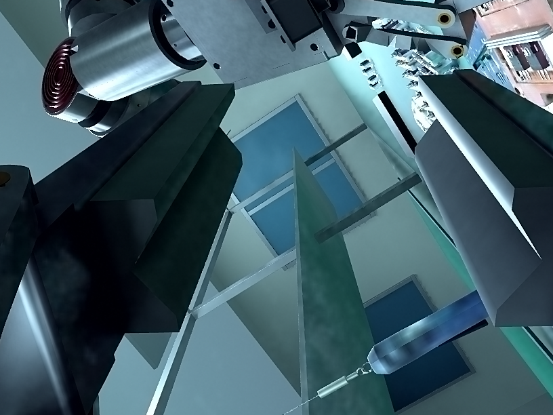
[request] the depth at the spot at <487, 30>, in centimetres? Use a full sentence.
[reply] The spot at <487, 30> lies at roughly 38.4 centimetres from the camera.
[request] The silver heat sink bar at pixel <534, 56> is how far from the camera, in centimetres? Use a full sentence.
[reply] The camera sees the silver heat sink bar at pixel <534, 56> at a depth of 32.2 centimetres.
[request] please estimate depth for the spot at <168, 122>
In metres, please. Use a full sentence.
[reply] The spot at <168, 122> appears at a camera distance of 0.088 metres.
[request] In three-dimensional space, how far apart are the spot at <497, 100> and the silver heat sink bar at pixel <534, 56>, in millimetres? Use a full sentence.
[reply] The segment joining the spot at <497, 100> and the silver heat sink bar at pixel <534, 56> has a length of 282 millimetres.
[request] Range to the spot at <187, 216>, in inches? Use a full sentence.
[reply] In camera coordinates, the spot at <187, 216> has a depth of 3.2 inches.
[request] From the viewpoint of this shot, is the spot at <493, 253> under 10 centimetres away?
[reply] Yes
